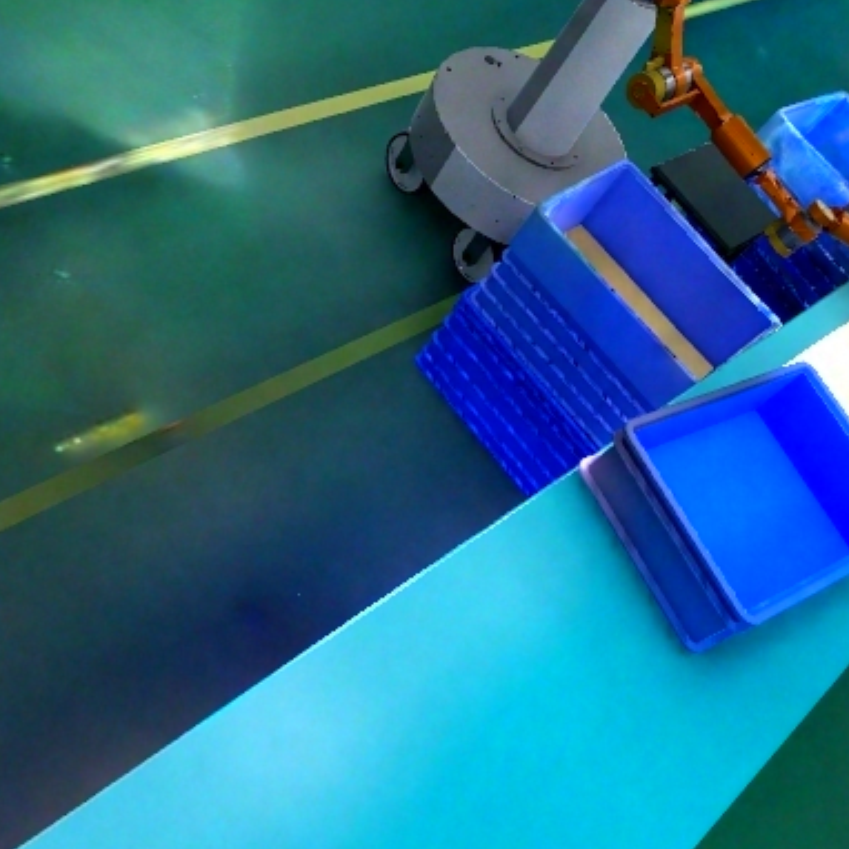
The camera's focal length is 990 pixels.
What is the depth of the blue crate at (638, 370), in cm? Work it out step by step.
Physical span ≈ 45.1 cm
Edges: (533, 375), (696, 231)
Apparent span = √((696 - 533)² + (375 - 231)²) = 217 px
Distance from the camera = focal length · physical span / apparent span = 990 · 45.1 / 217 = 205.8 cm
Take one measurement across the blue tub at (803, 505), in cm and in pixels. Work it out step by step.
Physical span ≈ 28.5 cm
Edges: (695, 398), (807, 597)
Apparent span = √((807 - 695)² + (597 - 398)²) = 228 px
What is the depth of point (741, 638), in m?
1.282
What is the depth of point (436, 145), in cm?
232.4
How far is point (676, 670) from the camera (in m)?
1.219
